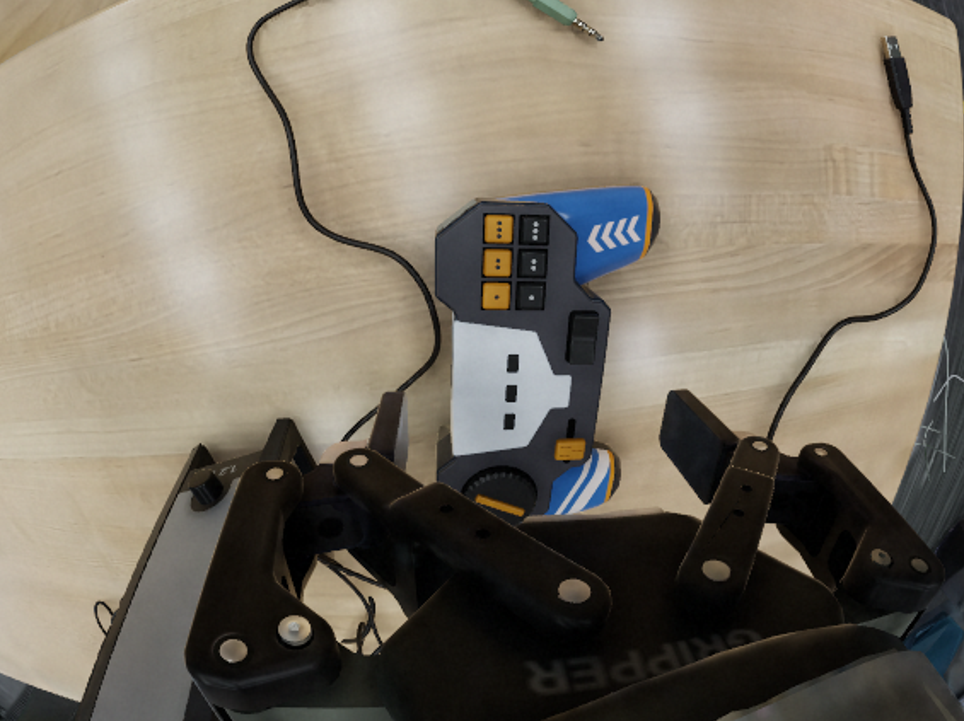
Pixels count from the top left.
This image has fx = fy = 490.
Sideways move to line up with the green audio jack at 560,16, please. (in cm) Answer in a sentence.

The left/right displacement of the green audio jack at 560,16 relative to the tool tip is 1.7 centimetres to the right.

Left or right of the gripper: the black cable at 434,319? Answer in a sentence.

To line up with the black cable at 434,319, the gripper must shift left.

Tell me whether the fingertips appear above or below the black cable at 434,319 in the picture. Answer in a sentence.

In the picture, the fingertips are below the black cable at 434,319.

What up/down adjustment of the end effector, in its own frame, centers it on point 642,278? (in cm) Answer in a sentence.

The gripper's vertical error to point 642,278, expressed in its own frame, is 2.9 centimetres up.

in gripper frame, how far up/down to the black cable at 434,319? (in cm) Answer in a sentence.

For the arm to point straight at the black cable at 434,319, its up/down shift in the gripper frame is 1.5 centimetres up.

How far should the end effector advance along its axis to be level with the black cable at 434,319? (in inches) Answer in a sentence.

Measured along the approach axis, the fingertips are short of the black cable at 434,319 by 1.7 inches.

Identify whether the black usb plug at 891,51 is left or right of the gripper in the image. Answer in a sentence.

Aligning the TCP with the black usb plug at 891,51 requires a shift to the right.

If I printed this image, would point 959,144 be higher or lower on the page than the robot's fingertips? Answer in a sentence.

In the image, point 959,144 appears higher than the robot's fingertips.

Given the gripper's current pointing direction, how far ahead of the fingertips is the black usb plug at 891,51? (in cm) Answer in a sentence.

Looking down the gripper's axis, the fingertips are behind the black usb plug at 891,51 by 4.9 centimetres.

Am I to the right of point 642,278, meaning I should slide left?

no

